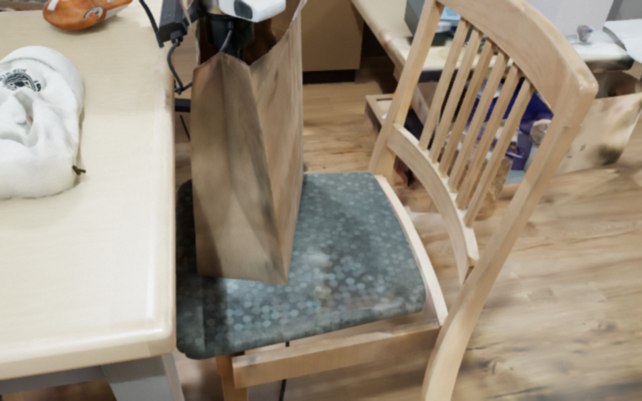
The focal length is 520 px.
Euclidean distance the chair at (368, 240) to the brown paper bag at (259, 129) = 13.7 inches
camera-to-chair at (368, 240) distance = 37.6 inches
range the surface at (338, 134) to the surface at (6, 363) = 69.3 inches
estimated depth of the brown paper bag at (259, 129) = 27.6 inches
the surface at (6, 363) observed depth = 15.7 inches
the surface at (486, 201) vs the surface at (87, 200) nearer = the surface at (87, 200)
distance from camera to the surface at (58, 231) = 19.7 inches
